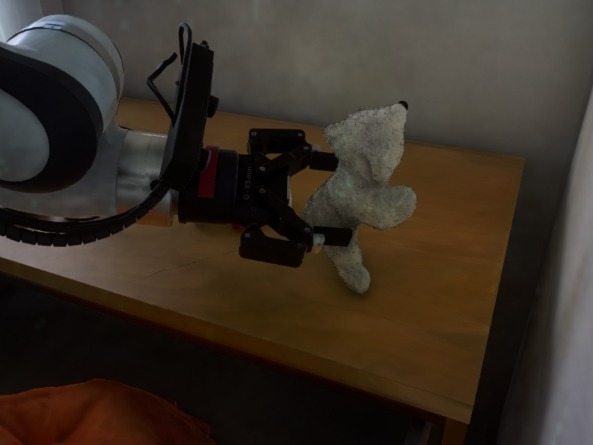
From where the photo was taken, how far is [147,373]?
2.527 ft

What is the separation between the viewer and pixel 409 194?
477 mm

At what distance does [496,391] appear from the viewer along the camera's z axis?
1.11 m

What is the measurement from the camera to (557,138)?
822 millimetres

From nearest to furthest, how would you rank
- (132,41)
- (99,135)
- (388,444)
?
(99,135)
(388,444)
(132,41)

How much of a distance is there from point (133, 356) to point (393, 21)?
630 mm

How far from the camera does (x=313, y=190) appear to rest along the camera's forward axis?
74.9 cm

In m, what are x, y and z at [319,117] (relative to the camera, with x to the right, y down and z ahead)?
(0.040, -0.182, 0.954)

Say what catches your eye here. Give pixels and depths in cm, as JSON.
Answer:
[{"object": "white teddy bear", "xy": [363, 169], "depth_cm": 49.0}]

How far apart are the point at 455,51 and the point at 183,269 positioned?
51.9cm

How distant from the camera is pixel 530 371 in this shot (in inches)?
27.34

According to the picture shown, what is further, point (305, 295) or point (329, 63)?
point (329, 63)

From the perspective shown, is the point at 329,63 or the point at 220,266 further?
the point at 329,63

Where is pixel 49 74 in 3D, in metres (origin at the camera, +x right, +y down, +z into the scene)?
(-0.163, -0.098, 0.361)

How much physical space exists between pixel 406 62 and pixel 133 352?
0.60 metres

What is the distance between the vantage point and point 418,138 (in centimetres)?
90.4

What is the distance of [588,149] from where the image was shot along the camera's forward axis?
619 millimetres

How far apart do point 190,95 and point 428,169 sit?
44.5 centimetres
